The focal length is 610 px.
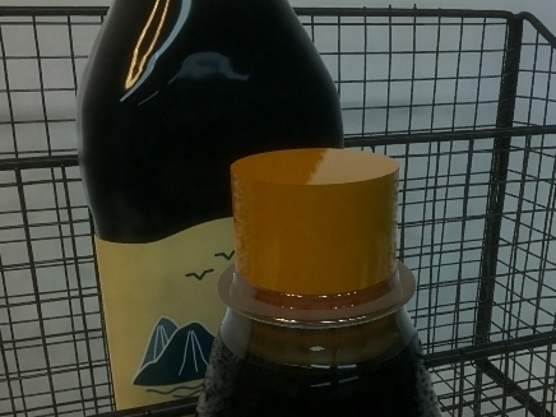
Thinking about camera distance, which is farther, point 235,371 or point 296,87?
point 296,87

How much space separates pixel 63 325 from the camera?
0.340 m

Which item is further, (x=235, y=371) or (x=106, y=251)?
(x=106, y=251)

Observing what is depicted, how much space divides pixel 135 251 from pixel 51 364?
0.793 feet

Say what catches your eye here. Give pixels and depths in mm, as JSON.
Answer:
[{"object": "black wire rack", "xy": [509, 344], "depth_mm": 151}, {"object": "seasoning bottle", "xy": [339, 371], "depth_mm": 84}]

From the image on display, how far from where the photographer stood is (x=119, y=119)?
12.8cm

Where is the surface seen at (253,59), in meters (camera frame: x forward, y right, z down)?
(0.134, -0.005, -0.032)

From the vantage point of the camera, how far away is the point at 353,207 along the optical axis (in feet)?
0.265

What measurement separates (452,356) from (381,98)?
0.234 metres

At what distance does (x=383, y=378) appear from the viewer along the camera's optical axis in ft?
0.280

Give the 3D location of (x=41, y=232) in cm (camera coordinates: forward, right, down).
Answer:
(32.3, -12.4, 1.3)

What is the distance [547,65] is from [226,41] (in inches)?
12.52

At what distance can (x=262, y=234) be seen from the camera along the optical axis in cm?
8.4

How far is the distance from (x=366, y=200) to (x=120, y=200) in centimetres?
6.9

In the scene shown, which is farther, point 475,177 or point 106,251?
point 475,177

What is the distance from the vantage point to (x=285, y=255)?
0.272ft

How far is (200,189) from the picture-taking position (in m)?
0.135

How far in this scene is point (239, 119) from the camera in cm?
13.4
